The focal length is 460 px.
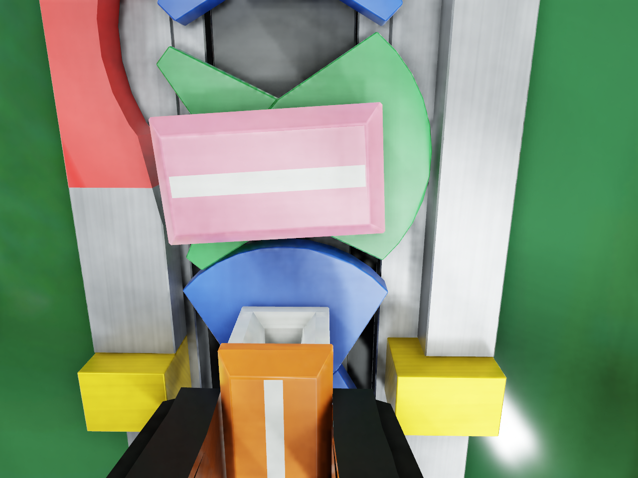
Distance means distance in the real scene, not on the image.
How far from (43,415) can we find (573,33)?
0.17 meters

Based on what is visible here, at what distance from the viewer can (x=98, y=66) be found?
3.15 inches

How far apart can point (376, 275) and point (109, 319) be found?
0.183ft

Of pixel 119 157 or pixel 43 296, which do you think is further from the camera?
pixel 43 296

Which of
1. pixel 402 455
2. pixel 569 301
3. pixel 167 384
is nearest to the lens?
pixel 402 455

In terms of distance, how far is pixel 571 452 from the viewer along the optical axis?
13.1 cm

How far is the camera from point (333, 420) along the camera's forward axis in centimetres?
7.2

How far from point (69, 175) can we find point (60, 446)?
91 millimetres

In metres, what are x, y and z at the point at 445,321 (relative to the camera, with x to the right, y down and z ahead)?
(0.026, 0.017, 0.093)

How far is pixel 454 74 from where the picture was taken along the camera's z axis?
3.13 inches

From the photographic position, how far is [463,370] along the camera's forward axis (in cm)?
9.1

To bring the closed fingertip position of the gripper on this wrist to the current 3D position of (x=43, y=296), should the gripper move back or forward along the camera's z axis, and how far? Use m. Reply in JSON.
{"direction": "forward", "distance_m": 0.029}

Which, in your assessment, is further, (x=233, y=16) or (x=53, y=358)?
(x=53, y=358)

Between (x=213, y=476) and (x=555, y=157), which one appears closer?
(x=213, y=476)

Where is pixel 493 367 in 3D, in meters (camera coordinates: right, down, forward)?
(0.035, 0.026, 0.092)

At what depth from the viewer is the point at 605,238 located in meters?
0.11

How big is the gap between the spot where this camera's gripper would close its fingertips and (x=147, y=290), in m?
0.03

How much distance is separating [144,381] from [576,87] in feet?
0.36

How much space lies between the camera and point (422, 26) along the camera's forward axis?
0.280 feet

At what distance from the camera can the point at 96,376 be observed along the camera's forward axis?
0.09 m

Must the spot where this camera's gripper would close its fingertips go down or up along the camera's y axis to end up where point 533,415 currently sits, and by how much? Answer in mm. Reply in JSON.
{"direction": "down", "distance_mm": 19}

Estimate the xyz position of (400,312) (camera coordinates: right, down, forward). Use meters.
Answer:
(0.018, 0.016, 0.102)

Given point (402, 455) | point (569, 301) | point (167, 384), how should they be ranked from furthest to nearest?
point (569, 301) → point (167, 384) → point (402, 455)

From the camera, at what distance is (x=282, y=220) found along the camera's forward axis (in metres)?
0.07

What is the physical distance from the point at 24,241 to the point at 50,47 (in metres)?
0.06

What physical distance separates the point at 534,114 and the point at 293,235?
70mm

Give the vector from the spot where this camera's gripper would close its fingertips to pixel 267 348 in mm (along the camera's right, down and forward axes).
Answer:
(-1, -12, -14)
